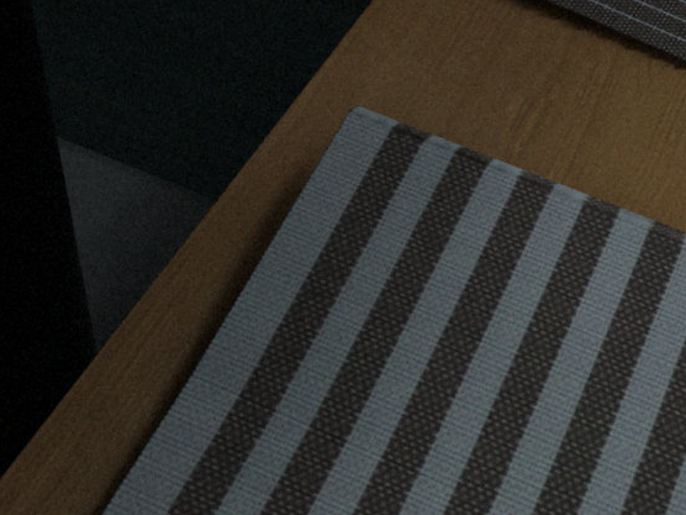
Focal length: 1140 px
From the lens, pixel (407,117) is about 44.1 cm away.
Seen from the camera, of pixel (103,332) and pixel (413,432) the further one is pixel (103,332).
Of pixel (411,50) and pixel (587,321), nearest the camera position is pixel (587,321).
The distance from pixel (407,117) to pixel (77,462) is 18.4 cm.
